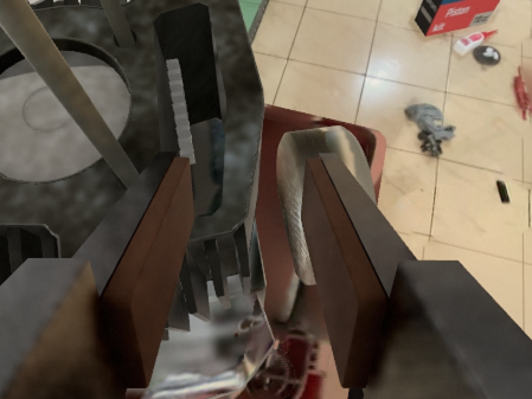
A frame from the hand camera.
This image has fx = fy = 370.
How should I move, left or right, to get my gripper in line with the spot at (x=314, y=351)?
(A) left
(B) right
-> B
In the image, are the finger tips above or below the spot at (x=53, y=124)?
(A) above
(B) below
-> B
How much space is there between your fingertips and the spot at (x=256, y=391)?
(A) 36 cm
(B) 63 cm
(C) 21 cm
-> C
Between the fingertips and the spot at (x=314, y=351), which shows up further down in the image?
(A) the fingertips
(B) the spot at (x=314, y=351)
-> B
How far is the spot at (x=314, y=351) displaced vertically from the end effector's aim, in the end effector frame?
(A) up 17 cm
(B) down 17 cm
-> B
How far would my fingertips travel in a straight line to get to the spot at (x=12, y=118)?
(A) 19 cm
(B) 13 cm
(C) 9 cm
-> C
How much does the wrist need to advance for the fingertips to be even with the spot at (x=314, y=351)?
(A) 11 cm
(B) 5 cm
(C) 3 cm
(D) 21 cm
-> A
